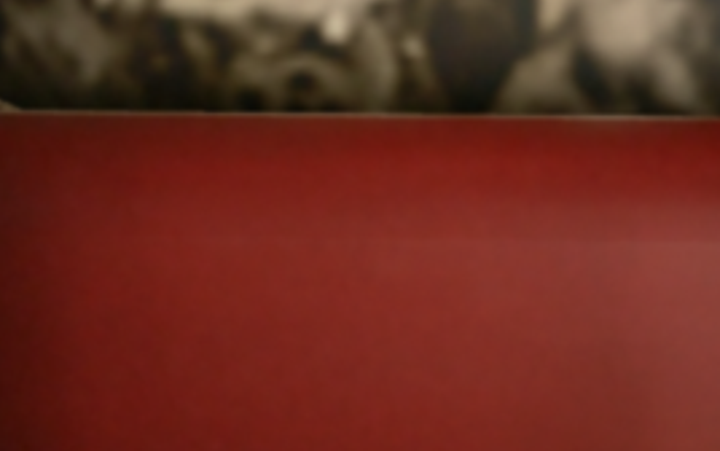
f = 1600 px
Measure the straight-line distance from the point at (444, 146) to the point at (186, 92). [inches]
=> Straight line: 1.0 inches.
i need the depth for the point at (329, 57)
[inches]
=> Estimated at 4.6 inches.
what is distance between the point at (315, 344) and the point at (662, 404)
[inches]
=> They're about 0.9 inches apart.
